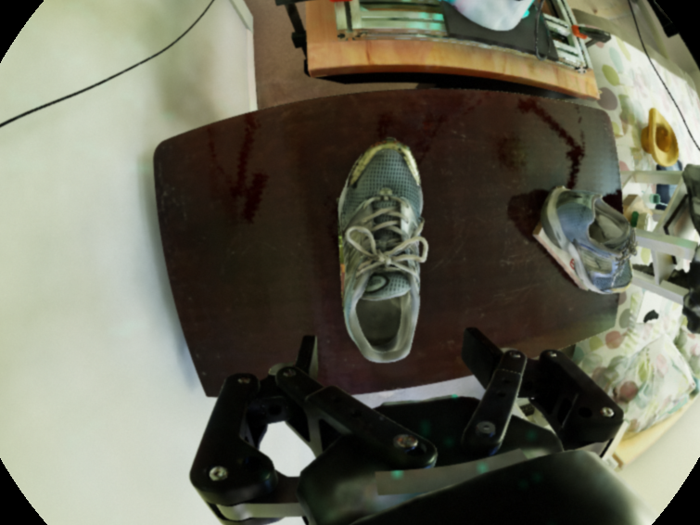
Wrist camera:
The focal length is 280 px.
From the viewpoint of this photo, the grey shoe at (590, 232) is 34 centimeters away.
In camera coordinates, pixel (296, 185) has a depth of 38 centimeters.
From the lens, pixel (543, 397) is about 10 centimeters away.
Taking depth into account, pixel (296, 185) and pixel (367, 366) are 30 centimeters apart.
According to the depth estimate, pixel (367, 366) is 43 centimeters from the camera.
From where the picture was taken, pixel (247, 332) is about 42 centimeters away.
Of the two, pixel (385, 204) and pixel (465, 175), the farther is pixel (465, 175).
